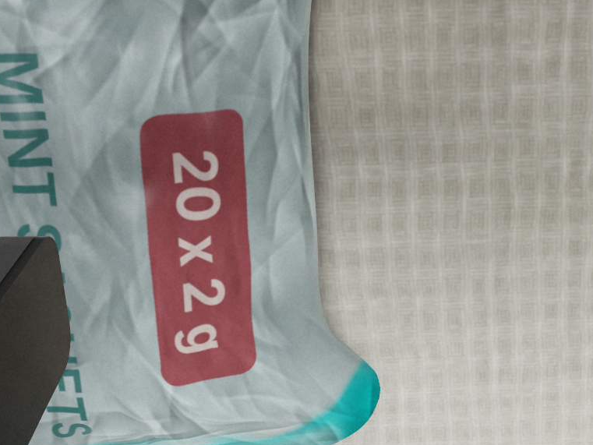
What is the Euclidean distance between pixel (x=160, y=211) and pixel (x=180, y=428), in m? The direct distance between pixel (x=160, y=211) and pixel (x=180, y=428) works out to 0.073 meters.
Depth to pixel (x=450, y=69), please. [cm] From where the picture was taken, pixel (x=450, y=69) is about 23.0 centimeters away.
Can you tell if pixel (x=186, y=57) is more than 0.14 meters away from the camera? yes
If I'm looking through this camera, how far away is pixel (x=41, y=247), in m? Seen from the camera, pixel (x=41, y=247) lies at a depth of 0.112 meters.
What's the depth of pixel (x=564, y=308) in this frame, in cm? Pixel (x=564, y=308) has a depth from the camera of 26.0 centimeters.
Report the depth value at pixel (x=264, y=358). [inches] Pixel (x=264, y=358) sits 9.5 inches from the camera.
